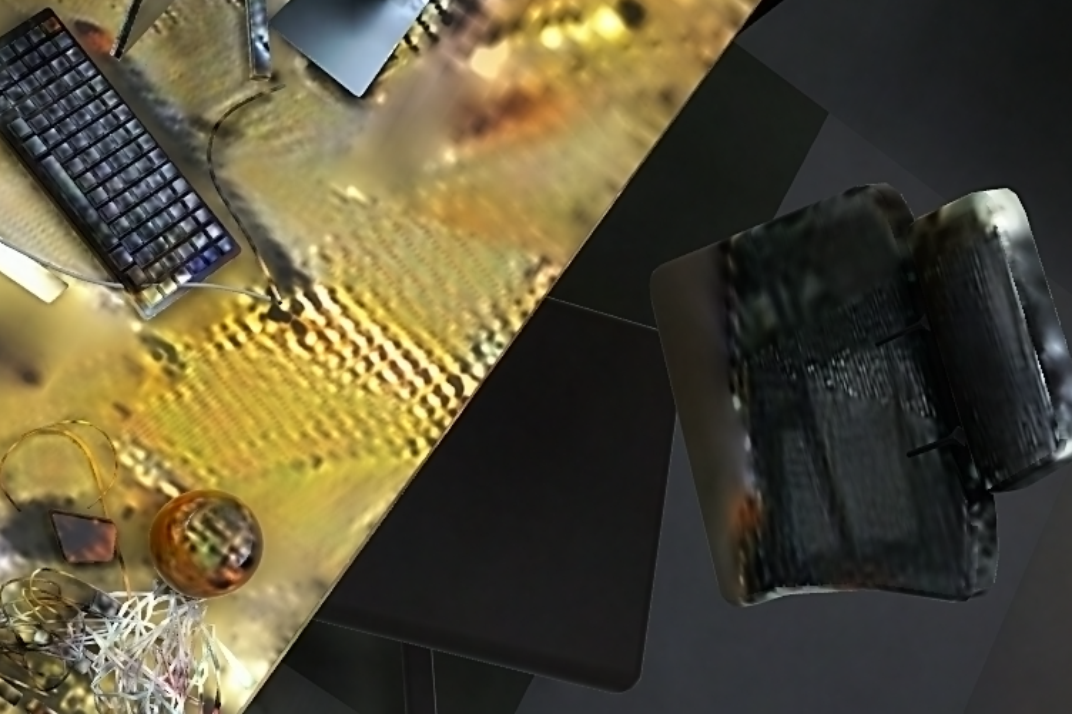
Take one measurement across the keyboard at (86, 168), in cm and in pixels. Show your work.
Actual span: about 12.7 cm
Endpoints: (48, 198), (143, 124)
Span in the image = sqrt((143 - 48)^2 + (198 - 124)^2) = 120 px
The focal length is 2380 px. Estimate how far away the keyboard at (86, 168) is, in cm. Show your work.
Distance = focal length * actual span / span in the image = 2380 * 12.7 / 120 = 251.9 cm
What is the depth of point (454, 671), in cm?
324.9
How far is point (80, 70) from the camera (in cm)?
245.2
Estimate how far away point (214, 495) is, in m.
2.330
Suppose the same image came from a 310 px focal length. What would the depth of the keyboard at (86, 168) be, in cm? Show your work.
Distance = focal length * actual span / span in the image = 310 * 12.7 / 120 = 32.8 cm
